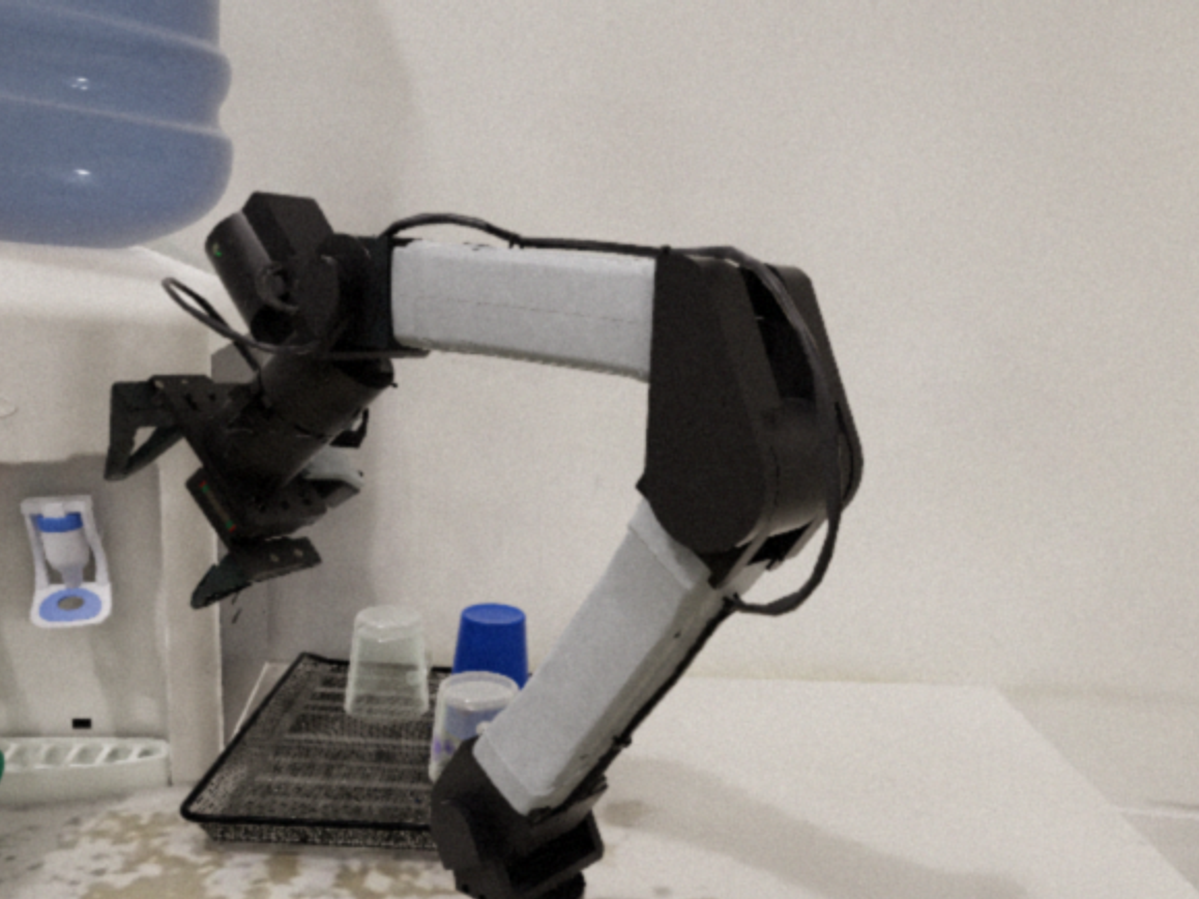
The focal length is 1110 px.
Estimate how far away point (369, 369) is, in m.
0.64
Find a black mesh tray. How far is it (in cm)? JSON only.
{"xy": [377, 825], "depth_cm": 76.8}
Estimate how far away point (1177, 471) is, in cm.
123.8
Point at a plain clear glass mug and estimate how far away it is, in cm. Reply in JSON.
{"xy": [375, 659], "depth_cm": 96.2}
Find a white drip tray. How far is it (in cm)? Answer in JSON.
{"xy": [108, 773], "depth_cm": 81.9}
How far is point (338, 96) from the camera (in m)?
0.95
